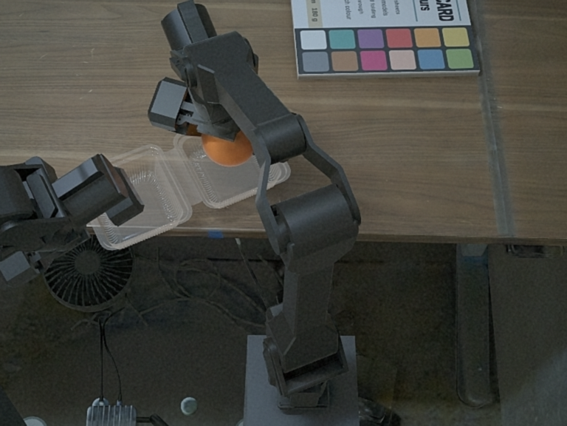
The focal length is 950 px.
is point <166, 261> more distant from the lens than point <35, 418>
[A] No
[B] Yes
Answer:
[B]
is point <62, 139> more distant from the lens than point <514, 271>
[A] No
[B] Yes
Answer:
[A]
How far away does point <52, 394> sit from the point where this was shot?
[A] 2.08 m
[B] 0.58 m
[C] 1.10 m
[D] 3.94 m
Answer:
[A]
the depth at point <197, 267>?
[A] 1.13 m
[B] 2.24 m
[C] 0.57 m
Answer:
[B]
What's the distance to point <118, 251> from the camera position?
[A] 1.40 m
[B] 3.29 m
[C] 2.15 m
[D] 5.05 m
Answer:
[C]
